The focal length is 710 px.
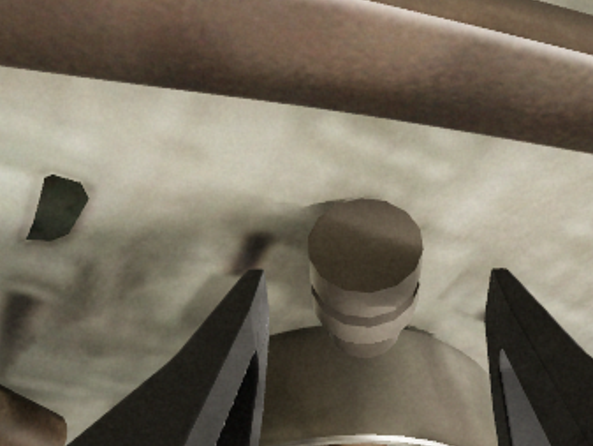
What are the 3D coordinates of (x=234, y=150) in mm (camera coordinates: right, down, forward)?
(-11, -13, 129)

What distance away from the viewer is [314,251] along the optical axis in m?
0.13

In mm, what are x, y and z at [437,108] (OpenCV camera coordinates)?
(21, -17, 103)

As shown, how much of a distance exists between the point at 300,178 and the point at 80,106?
1.61 inches

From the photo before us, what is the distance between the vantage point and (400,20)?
0.301 feet

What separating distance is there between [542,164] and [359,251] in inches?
1.53

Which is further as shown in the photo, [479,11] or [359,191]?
[359,191]

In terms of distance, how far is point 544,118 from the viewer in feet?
0.34

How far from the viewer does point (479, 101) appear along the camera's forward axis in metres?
0.10

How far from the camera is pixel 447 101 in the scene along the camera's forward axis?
102 millimetres

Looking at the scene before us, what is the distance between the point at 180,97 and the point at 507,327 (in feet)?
0.22

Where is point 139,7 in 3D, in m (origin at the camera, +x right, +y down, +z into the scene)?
(-0.019, -0.027, 0.090)

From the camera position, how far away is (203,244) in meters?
0.15

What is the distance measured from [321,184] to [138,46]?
0.05m

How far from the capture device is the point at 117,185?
135mm

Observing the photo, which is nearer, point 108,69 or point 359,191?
point 108,69

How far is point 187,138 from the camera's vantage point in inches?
4.96

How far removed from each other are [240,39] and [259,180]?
4.5cm

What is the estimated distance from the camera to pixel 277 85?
0.329 feet

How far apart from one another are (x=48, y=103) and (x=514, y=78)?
0.244 feet
